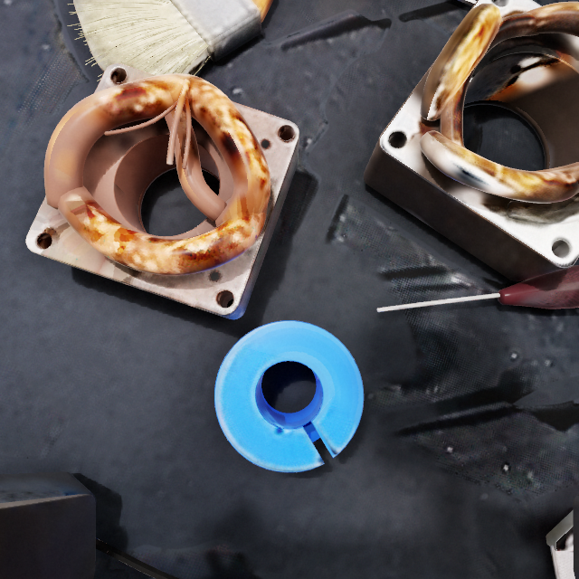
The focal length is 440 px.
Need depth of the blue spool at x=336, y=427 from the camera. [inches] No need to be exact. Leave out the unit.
6

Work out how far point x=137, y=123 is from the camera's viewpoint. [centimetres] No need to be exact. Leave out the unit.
16

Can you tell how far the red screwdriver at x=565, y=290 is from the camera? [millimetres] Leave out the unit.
169

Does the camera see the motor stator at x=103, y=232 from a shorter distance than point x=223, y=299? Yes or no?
yes

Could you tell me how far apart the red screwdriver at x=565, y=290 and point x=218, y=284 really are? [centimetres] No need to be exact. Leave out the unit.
13

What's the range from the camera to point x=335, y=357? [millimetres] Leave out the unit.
148

